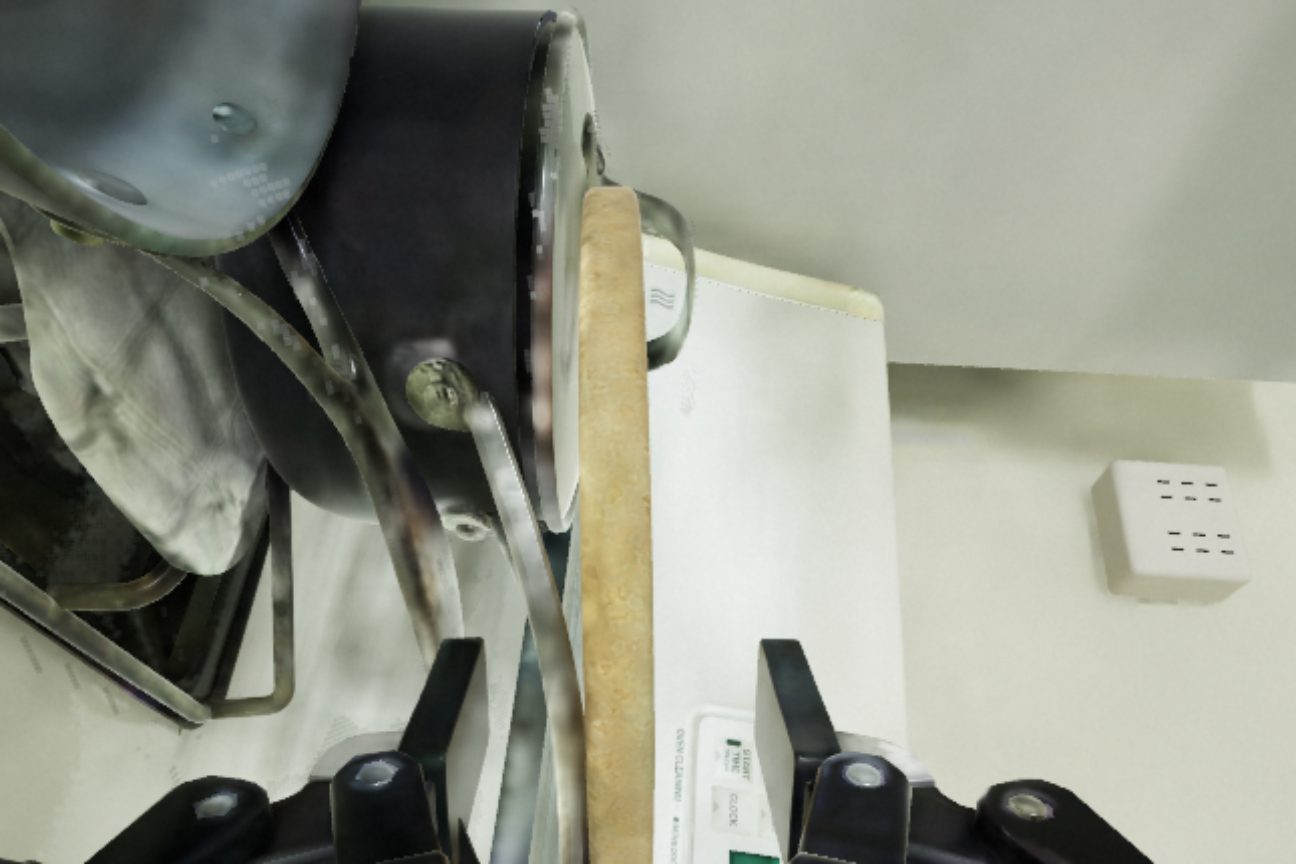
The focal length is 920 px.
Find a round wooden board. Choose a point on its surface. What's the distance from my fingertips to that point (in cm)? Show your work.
Where the fingertips would meet: pixel (620, 679), depth ≈ 16.7 cm
Round wooden board: pixel (615, 352), depth ≈ 16.0 cm
Ahead = object depth - fingertip depth = 16.0 - 16.7 = -0.7 cm
Right of the fingertips ≈ -0.1 cm
Down from the fingertips ≈ -5.8 cm
Straight-line distance = sqrt(ahead^2 + right^2 + down^2) = sqrt((-0.7)^2 + (-0.1)^2 + (-5.8)^2) = 5.8 cm
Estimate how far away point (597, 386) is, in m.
0.16
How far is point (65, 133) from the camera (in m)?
0.17
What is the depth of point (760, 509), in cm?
43.3
